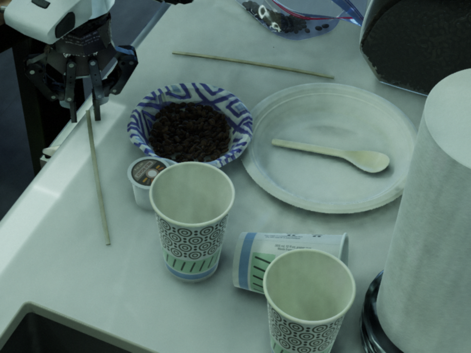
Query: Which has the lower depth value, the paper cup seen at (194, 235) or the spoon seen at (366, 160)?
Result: The paper cup
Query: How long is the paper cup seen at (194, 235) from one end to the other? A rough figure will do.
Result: Approx. 0.13 m
